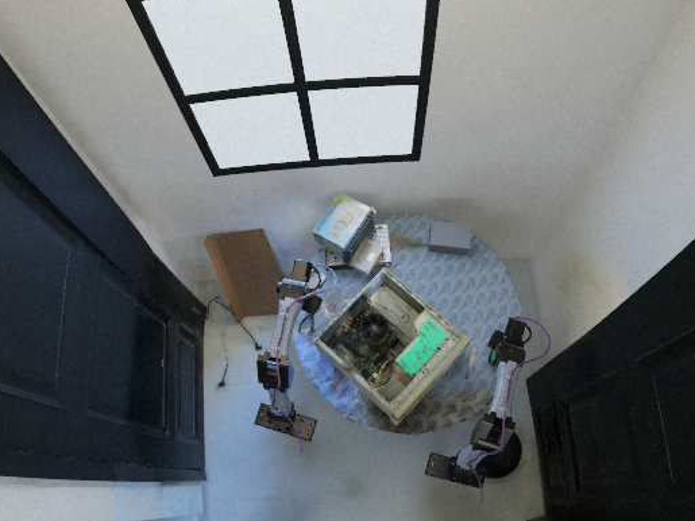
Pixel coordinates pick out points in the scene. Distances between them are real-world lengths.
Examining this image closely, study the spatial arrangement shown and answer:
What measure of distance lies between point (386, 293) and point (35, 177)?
49.65 inches

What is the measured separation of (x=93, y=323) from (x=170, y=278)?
0.69m

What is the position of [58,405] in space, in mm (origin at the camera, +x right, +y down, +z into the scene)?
(-767, 375, 1242)

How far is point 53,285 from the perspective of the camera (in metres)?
1.29

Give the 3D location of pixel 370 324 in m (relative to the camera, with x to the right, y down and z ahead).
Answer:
(0.080, 0.222, 1.848)

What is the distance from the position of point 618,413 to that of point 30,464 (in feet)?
5.32

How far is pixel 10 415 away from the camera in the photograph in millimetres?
1022

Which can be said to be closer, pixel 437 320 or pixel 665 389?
pixel 665 389

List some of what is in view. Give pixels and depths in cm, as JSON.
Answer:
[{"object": "beige computer case", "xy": [443, 342], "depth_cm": 173.4}, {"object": "grey block", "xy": [450, 243], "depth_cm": 197.7}, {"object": "silver car stereo", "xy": [346, 234], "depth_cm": 192.1}, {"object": "brown rectangular panel", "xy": [240, 267], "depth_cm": 240.4}]

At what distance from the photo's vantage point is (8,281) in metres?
1.09

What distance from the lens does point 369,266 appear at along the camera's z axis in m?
1.95

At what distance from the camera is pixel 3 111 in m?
1.02

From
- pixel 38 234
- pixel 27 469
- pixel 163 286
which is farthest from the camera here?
pixel 163 286

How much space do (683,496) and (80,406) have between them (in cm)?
163.3

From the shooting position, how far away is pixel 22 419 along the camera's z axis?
1067 mm

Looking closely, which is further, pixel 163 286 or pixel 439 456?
pixel 163 286

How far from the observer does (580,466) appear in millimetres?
1801

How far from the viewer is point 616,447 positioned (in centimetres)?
146.6
